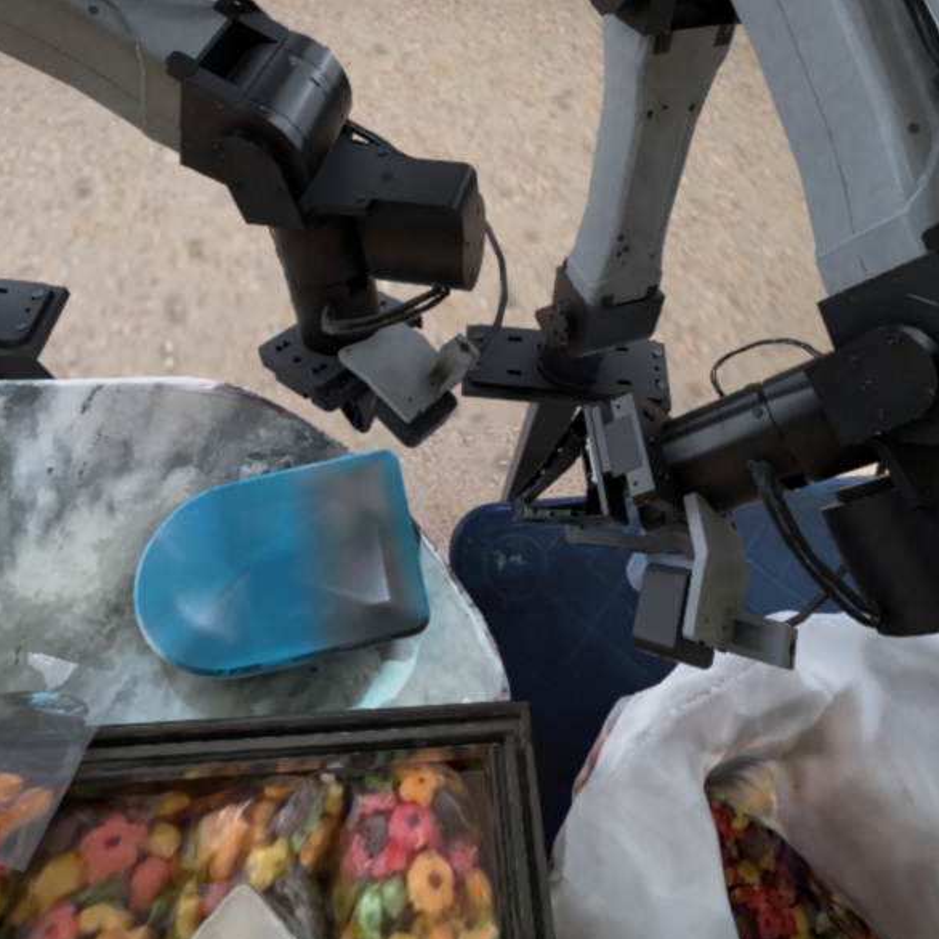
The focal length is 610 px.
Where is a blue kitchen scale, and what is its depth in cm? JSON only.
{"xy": [346, 580], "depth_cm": 46.4}
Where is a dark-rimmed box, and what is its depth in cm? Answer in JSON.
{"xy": [287, 747], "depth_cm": 26.4}
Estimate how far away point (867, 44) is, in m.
0.219
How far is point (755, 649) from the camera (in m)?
0.292
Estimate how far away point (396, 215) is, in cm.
33.2
